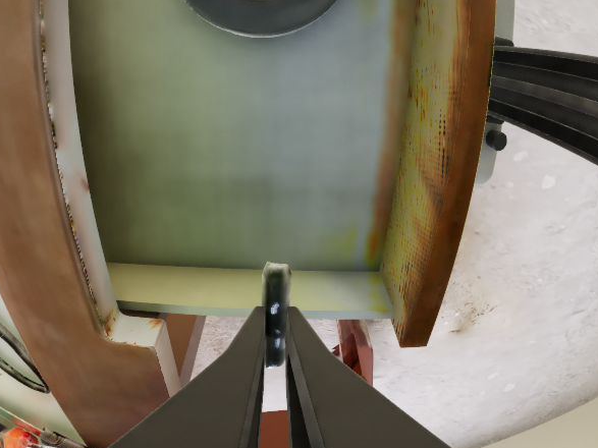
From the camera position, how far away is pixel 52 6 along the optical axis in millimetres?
96

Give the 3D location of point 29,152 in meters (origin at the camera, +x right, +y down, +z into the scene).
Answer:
(-0.105, -0.029, 0.112)

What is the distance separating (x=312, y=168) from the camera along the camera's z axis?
18.4 cm

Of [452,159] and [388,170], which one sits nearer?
[452,159]

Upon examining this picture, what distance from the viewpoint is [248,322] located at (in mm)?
93

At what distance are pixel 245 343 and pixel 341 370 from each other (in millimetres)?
24

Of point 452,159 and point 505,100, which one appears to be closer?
point 452,159

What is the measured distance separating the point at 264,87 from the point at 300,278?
0.106m

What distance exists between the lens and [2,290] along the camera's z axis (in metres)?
0.143

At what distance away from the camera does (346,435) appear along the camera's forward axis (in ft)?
0.154

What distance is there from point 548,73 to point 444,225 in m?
0.328

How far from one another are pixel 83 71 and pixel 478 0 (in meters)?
0.182

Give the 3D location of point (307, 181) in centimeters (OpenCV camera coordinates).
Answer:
(0.4, -2.2, 18.8)

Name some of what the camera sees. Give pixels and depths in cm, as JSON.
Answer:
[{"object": "black tape roll", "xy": [273, 7], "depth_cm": 13.1}]

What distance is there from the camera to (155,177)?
18.3 centimetres

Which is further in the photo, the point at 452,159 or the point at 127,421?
the point at 127,421

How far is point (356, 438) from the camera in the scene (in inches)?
1.82

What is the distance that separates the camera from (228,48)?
0.155 meters
